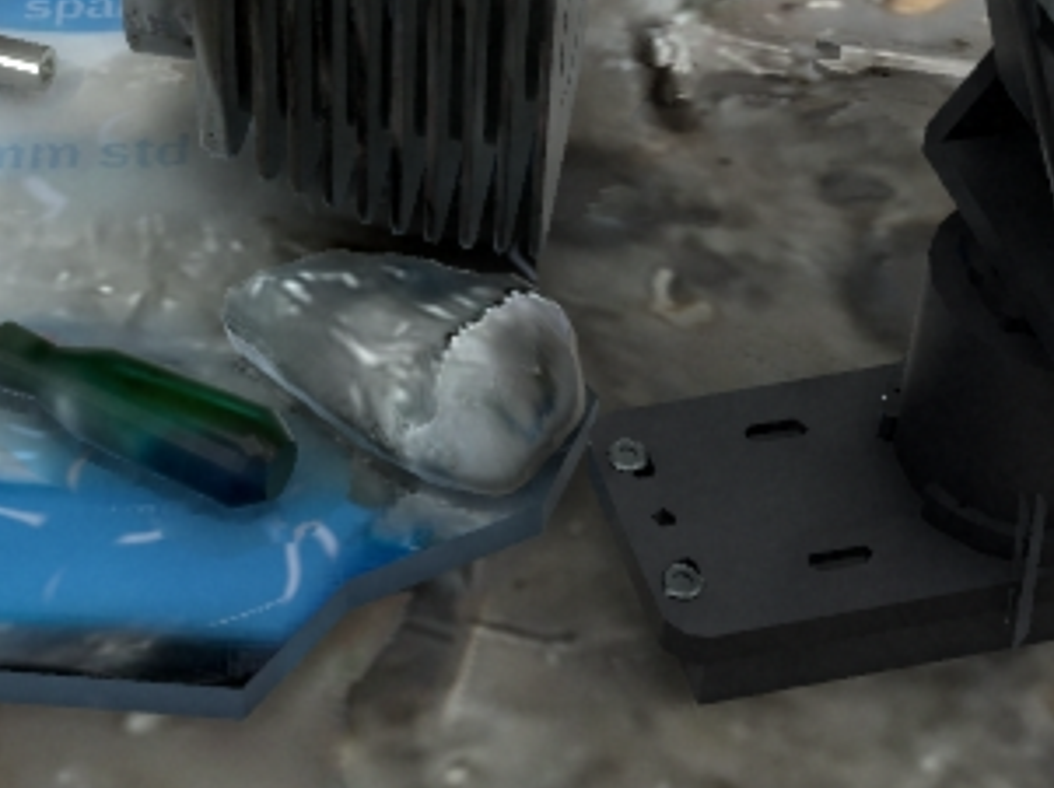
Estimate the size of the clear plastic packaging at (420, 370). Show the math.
Real span ~ 9.1 cm
Endpoints: (228, 336), (584, 399)
Apparent span = sqrt((584 - 228)**2 + (399 - 336)**2) = 362 px
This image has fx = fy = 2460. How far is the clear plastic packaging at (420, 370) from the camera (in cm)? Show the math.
Depth = focal length * real span / apparent span = 2460 * 9.1 / 362 = 61.8 cm
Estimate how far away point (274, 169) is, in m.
0.677
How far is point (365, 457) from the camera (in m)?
0.615
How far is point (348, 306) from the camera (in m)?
0.616
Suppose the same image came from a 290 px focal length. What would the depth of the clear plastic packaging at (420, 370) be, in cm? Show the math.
Depth = focal length * real span / apparent span = 290 * 9.1 / 362 = 7.3 cm
